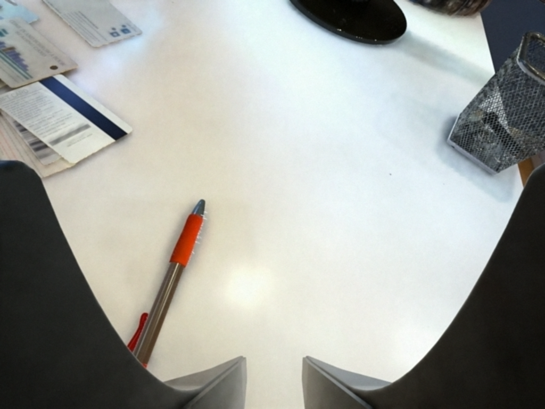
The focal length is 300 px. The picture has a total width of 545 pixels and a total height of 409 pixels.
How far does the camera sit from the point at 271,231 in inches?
9.51

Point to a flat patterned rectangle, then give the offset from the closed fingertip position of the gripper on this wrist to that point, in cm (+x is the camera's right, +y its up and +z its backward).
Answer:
(26, 60), offset (-20.7, 18.2, -13.7)

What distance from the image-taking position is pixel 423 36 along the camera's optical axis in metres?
0.497

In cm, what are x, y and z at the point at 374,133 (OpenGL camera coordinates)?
(11.5, 8.0, -33.8)

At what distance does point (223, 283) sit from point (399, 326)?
140mm

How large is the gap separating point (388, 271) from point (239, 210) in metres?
0.136

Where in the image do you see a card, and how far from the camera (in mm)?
[44, 149], 218 mm

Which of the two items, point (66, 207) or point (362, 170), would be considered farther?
point (362, 170)

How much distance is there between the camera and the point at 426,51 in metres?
0.473

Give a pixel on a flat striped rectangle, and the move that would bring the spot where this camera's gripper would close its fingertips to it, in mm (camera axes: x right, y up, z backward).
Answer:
[44, 109], offset (-178, 136, -119)

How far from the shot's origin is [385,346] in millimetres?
220

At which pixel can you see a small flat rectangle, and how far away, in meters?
(99, 22), 0.303 meters

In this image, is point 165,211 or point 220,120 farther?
point 220,120

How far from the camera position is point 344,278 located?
23.9cm

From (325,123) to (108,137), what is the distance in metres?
0.209

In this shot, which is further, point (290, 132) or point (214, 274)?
point (290, 132)

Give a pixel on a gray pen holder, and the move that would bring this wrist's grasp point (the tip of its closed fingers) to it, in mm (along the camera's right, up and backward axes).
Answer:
(455, 138), offset (226, 143, -258)

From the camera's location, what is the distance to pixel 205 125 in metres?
0.277

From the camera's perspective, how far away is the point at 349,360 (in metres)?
0.209

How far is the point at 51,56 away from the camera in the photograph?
26.1 cm

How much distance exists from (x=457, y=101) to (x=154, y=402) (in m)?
0.504

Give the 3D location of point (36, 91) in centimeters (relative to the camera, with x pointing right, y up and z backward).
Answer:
(-18.8, 9.0, -23.9)
